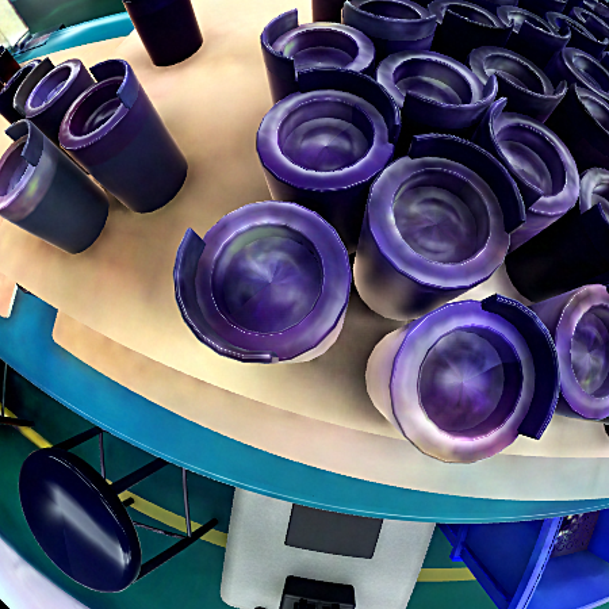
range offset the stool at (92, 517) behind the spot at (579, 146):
35.6 cm
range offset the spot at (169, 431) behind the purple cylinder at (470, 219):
9.5 cm
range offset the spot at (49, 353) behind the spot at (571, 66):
10.9 cm
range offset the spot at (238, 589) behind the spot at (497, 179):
55.1 cm
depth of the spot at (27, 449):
89.9 cm
